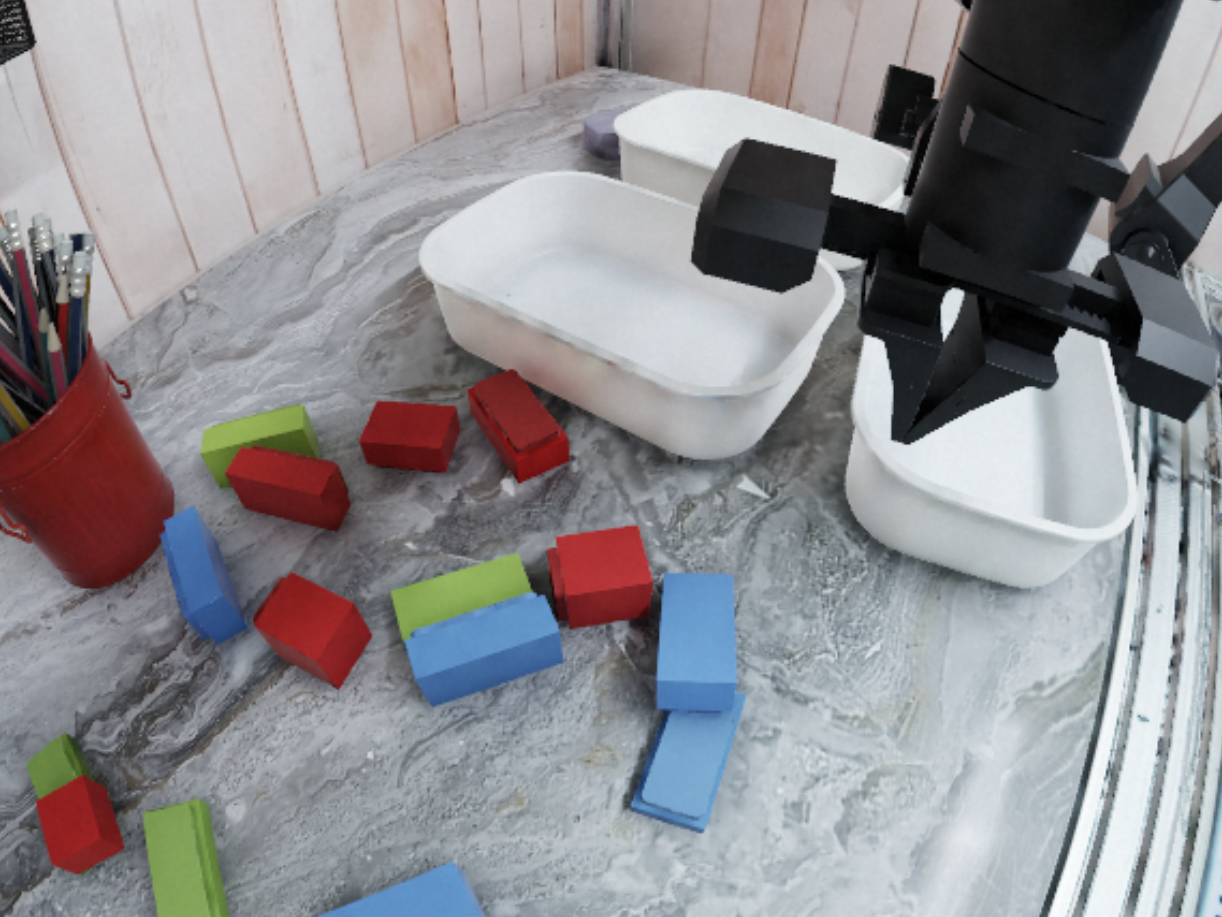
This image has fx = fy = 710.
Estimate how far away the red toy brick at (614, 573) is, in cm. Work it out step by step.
Real size ~ 4.3 cm
Edge pixels: (552, 584), (648, 568)
Size in the image = sqrt((648 - 552)**2 + (584 - 568)**2) = 97 px
Depth = focal length * real size / size in the image = 710 * 4.3 / 97 = 31.5 cm
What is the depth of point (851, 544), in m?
0.370
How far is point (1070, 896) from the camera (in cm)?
25.4
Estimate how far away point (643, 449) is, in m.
0.400
